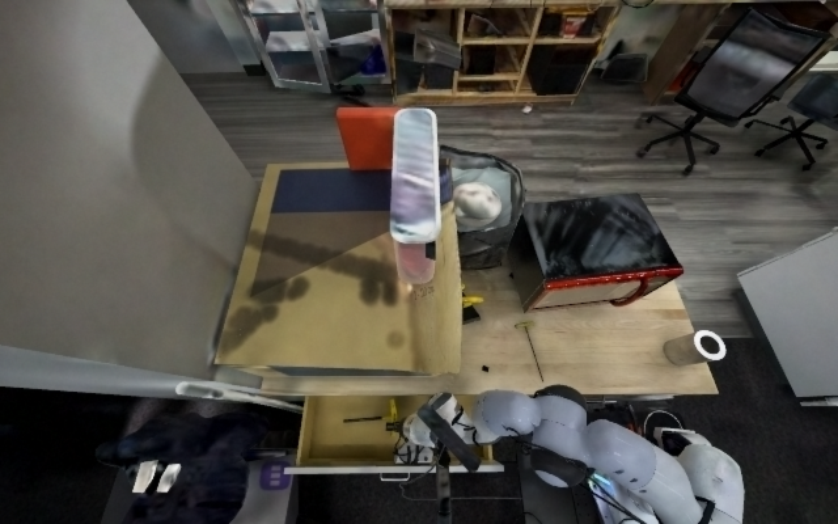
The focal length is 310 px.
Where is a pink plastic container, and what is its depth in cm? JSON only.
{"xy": [417, 260], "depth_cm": 82.2}
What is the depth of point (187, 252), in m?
0.813
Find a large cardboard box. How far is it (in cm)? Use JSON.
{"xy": [330, 292], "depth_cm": 96.8}
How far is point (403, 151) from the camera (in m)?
0.854
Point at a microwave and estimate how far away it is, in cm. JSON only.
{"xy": [583, 237], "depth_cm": 111.1}
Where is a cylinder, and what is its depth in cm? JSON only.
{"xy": [710, 350], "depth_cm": 110.2}
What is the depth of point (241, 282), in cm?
98.9
